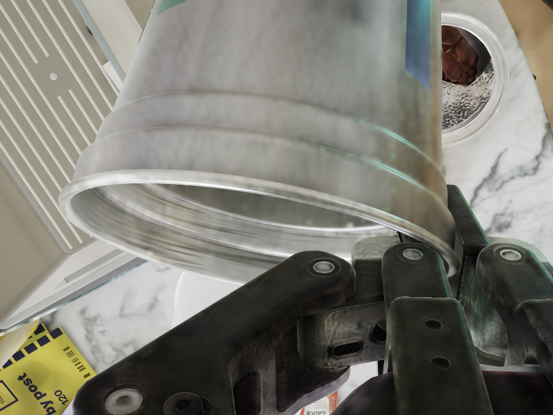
(1) Identify whichever of point x=69, y=366 and point x=374, y=330 lies farther from the camera.
Solution: The more distant is point x=69, y=366.
(2) Identify the one closer to the camera: point x=116, y=240 or point x=355, y=123.
Solution: Going with point x=355, y=123.
(3) How much more distant than point x=194, y=122 is point x=70, y=317 in millimetres?
Solution: I'd say 385 mm.
(4) please estimate depth for point x=130, y=339
Report lengths in millimetres.
Solution: Looks like 502 mm.
(5) need distance point x=130, y=339 to point x=70, y=317
Report lengths in millimetres.
Solution: Looks like 51 mm.
